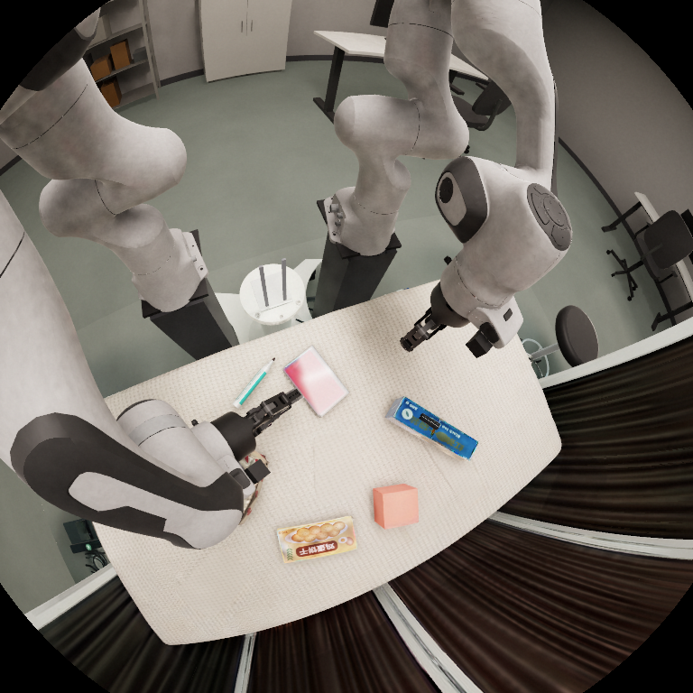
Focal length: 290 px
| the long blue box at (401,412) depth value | 55 centimetres |
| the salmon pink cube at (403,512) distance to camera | 47 centimetres |
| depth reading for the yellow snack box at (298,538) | 47 centimetres |
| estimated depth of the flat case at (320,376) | 58 centimetres |
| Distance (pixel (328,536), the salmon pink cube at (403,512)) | 15 centimetres |
